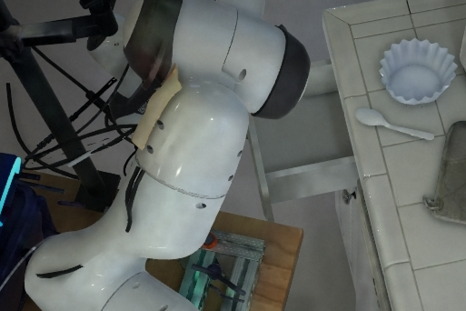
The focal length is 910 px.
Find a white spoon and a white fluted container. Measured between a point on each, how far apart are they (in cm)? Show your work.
White spoon: at (369, 119), depth ≈ 153.2 cm
White fluted container: at (413, 66), depth ≈ 158.3 cm
Offset in the image plane ≈ 12.5 cm
Depth offset = 158.3 - 153.2 = 5.1 cm
Straight-line distance = sqrt(offset in the image plane^2 + depth offset^2) = sqrt(12.5^2 + 5.1^2) = 13.5 cm
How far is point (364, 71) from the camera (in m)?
1.582
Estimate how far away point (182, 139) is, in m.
0.956
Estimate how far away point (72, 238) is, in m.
1.059
